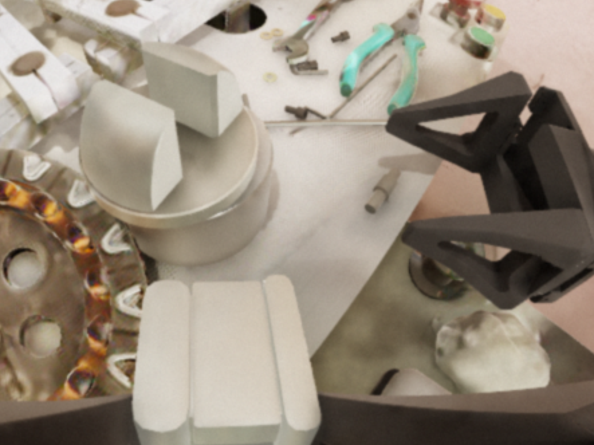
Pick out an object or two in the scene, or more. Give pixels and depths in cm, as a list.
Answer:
- metal fixture (125, 15): 22.8 cm
- silver slotted cylindrical fixture (172, 156): 15.3 cm
- grey grooved block (240, 335): 9.3 cm

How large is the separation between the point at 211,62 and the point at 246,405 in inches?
5.03

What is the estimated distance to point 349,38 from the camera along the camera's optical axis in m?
0.319

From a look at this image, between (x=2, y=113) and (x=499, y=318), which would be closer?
(x=2, y=113)

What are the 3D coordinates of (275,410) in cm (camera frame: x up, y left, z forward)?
(-3.7, 0.3, 7.9)

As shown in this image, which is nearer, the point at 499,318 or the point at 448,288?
the point at 499,318

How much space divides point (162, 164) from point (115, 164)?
17mm

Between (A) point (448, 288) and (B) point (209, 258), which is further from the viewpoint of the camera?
(A) point (448, 288)

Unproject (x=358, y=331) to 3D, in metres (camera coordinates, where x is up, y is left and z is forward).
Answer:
(-0.271, -0.159, 1.054)

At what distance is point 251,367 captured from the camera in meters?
0.086

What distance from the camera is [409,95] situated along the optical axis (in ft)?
0.922

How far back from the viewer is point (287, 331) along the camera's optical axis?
0.095 meters

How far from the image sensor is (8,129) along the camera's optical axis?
0.642 feet

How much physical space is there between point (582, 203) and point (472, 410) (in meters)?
0.171

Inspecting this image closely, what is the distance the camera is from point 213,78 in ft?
0.509

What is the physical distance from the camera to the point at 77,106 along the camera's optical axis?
0.769 ft

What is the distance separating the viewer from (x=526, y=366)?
892mm

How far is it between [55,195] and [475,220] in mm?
187
